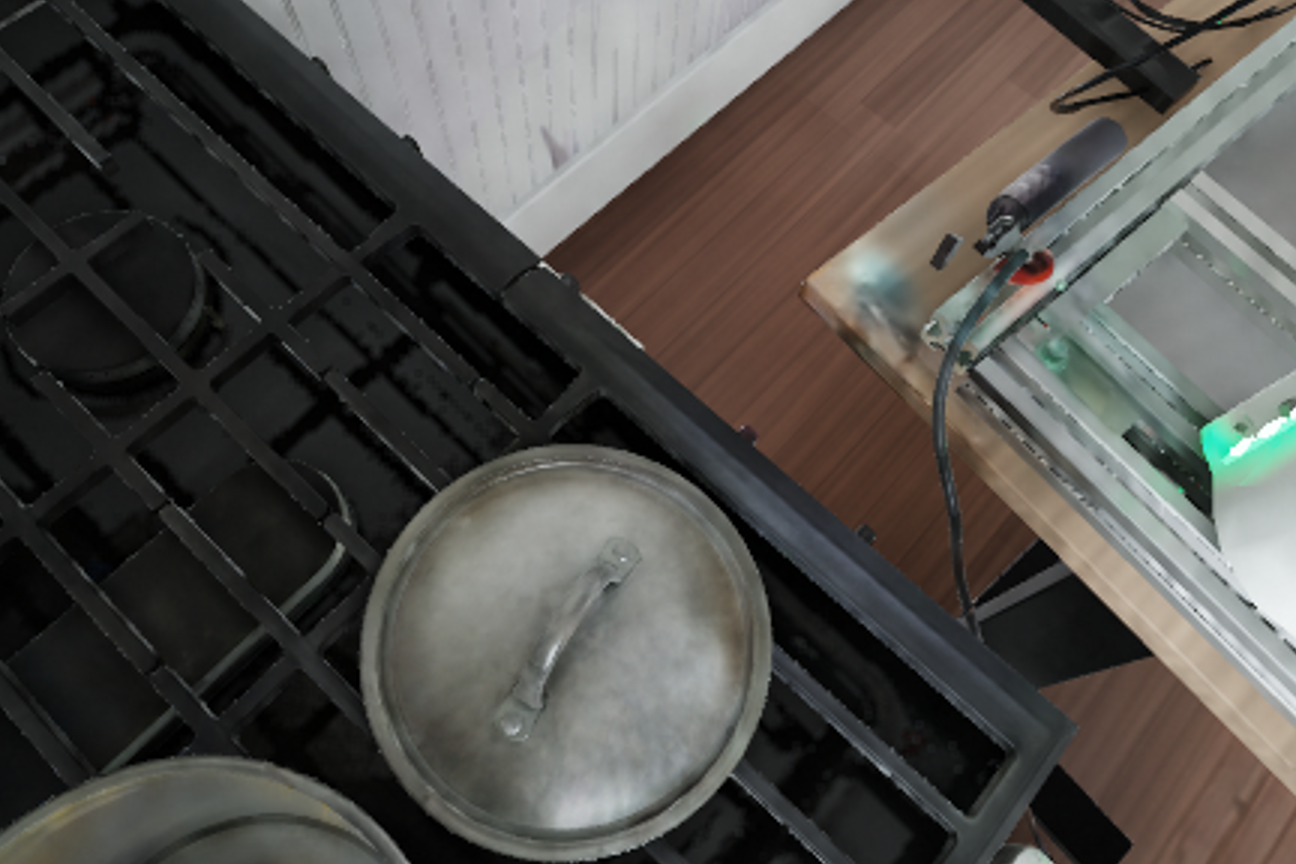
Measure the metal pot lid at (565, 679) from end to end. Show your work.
Real size ≈ 19.3 cm
Endpoints: (565, 444), (565, 860)
Size in the image = 860 - 444 = 416 px
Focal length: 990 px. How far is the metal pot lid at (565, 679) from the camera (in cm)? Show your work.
Depth = focal length · real size / size in the image = 990 · 19.3 / 416 = 45.9 cm
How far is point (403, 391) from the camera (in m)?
0.590
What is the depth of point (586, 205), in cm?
163.3
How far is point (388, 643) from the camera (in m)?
0.469
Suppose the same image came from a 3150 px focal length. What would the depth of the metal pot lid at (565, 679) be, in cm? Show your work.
Depth = focal length · real size / size in the image = 3150 · 19.3 / 416 = 146.1 cm
